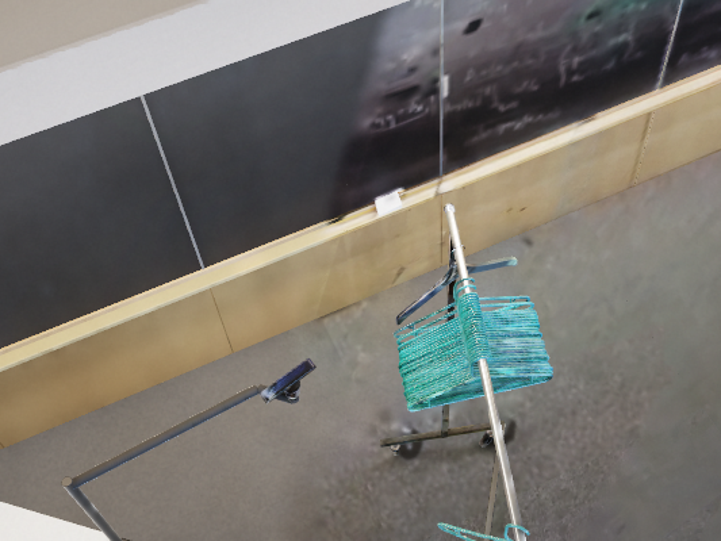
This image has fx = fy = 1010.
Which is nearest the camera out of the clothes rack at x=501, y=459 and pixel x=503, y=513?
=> clothes rack at x=501, y=459
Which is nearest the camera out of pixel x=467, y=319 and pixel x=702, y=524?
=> pixel x=467, y=319
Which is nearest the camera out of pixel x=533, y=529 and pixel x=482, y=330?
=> pixel x=482, y=330
